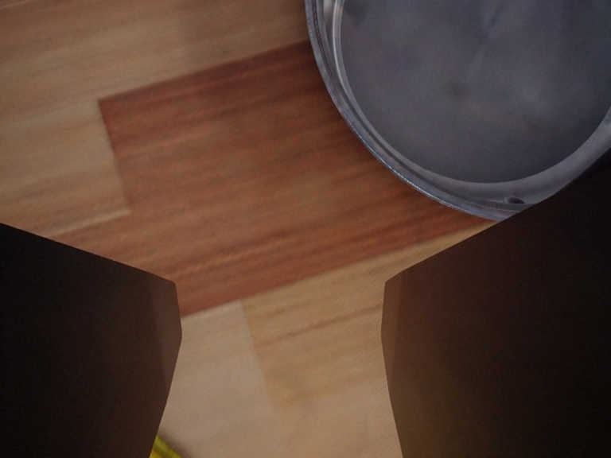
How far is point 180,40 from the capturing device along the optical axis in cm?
16.6

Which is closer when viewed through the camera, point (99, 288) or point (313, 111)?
point (99, 288)

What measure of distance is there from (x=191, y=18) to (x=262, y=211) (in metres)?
0.053

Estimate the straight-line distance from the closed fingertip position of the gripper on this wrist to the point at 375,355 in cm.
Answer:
6.9

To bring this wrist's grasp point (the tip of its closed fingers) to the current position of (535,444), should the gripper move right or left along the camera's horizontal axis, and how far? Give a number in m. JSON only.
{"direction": "right", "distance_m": 0.019}

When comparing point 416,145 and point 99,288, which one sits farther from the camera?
point 416,145

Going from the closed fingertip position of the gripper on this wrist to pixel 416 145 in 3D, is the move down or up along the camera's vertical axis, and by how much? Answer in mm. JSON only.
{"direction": "up", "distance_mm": 34}

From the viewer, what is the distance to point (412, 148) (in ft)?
0.552

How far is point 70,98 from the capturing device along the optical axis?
0.164 meters

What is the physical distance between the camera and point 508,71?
17.1cm

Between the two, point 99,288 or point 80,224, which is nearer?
point 99,288

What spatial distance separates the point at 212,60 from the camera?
0.167 m

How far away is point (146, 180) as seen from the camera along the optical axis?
0.165m

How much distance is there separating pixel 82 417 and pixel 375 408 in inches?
4.52

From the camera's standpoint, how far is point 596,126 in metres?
0.172

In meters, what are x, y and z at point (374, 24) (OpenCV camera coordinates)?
(0.018, -0.053, 0.168)

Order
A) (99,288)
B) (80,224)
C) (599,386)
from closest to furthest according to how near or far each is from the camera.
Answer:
(599,386) → (99,288) → (80,224)

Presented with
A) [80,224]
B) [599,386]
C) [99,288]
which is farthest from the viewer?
[80,224]

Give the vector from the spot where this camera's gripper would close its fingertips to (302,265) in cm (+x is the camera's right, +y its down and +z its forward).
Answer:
(0.3, -0.3, 6.1)

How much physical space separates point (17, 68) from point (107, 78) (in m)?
0.022

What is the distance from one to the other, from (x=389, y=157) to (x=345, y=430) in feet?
0.244

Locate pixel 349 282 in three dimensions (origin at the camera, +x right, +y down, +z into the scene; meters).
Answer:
(0.011, 0.014, 0.168)

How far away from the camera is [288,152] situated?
0.551ft

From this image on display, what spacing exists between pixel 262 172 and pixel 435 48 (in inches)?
2.19

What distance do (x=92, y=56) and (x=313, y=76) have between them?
5.6 cm

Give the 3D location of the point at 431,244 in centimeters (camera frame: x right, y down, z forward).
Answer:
(3.3, 0.4, 17.0)

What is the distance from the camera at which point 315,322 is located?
16.8 centimetres
